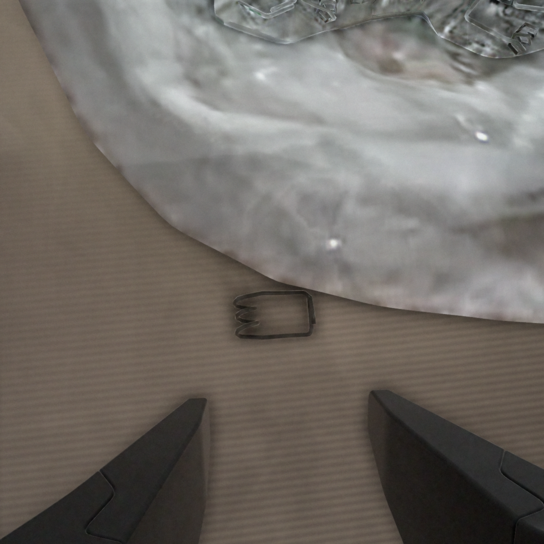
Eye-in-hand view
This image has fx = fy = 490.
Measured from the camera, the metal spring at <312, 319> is 12.8 centimetres away.
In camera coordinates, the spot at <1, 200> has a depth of 13.5 centimetres.
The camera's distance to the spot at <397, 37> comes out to 15.2 centimetres.
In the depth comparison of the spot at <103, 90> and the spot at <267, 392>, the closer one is the spot at <103, 90>.
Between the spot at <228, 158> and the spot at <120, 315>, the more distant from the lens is the spot at <120, 315>.
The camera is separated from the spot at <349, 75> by 13.7 centimetres.
